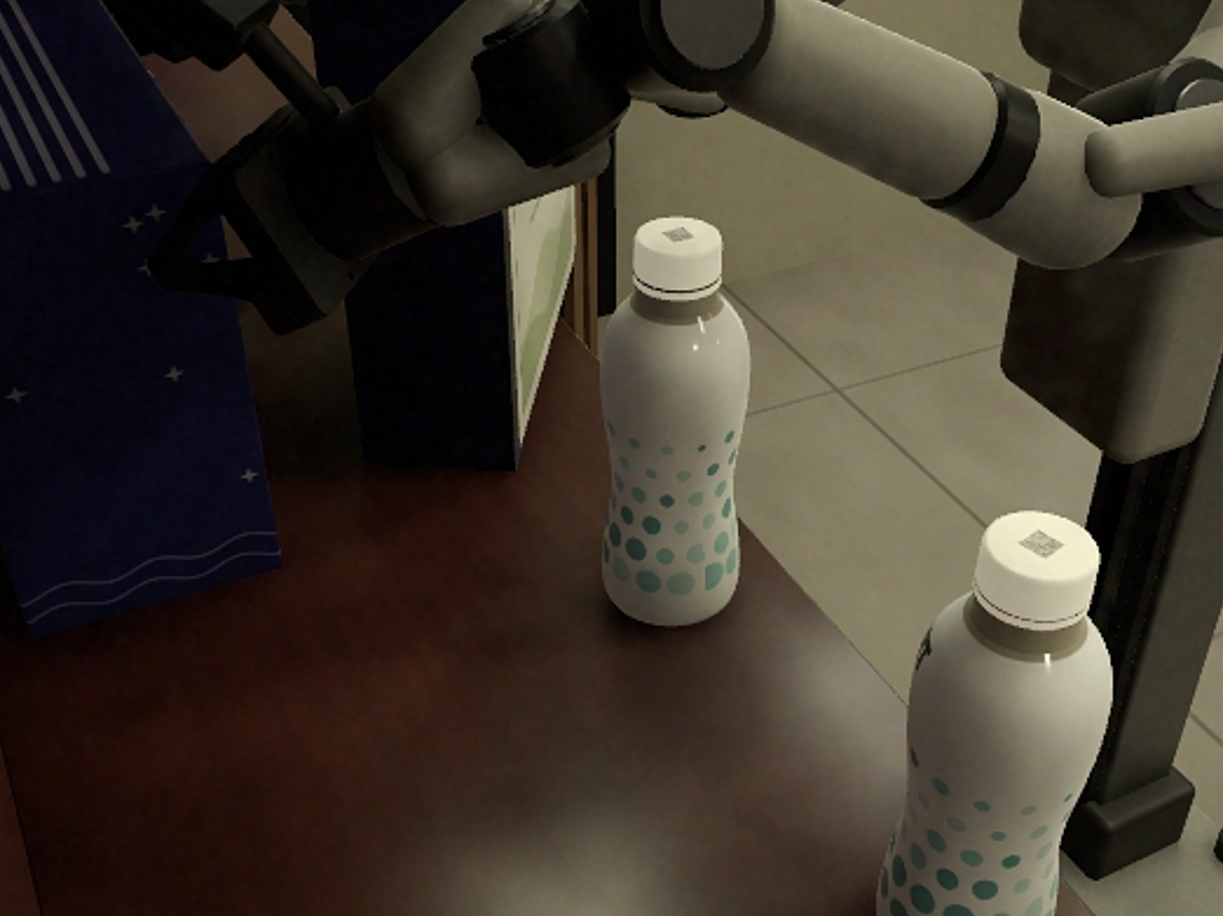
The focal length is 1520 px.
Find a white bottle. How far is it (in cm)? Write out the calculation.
Location: (971, 682)
Edges: (906, 777), (1070, 815)
Size in the image = √((1070 − 906)² + (815 − 777)²) = 168 px
Actual size ≈ 6.0 cm
Distance from the camera = focal length × actual size / size in the image = 1520 × 6.0 / 168 = 54.3 cm
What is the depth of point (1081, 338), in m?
1.186
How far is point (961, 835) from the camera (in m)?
0.551
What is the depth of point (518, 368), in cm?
84.2
